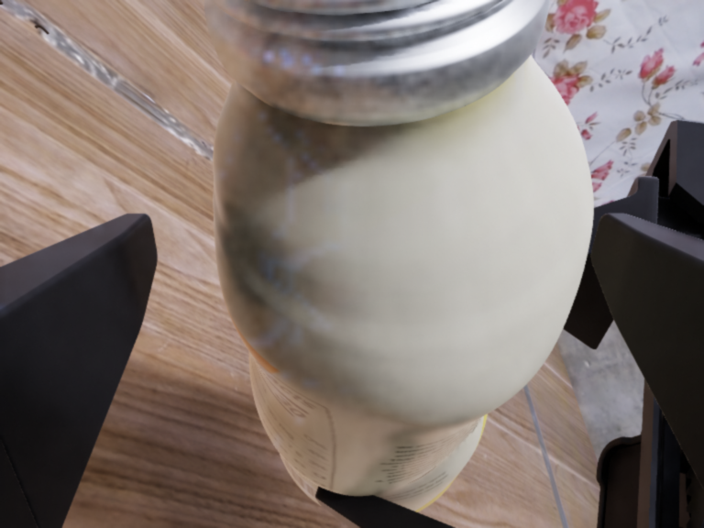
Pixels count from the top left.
**how much farther is the spot at (686, 4) compared to the spot at (224, 51)
I need it in inches.**
About 23.6 inches

**What's the depth of the spot at (224, 432) in this frame, in inches?**
About 11.9 inches

**In this picture, how far from the camera is the spot at (174, 118), in inches?**
About 15.4 inches

**please estimate depth for the spot at (376, 222)
I need it in inches.**
About 2.7 inches

**how far away is the spot at (63, 206) from the camera in this shot
I need it in inches.**
About 11.2 inches

**Along the viewing direction, how far away is the spot at (173, 346), in inches?**
About 11.8 inches

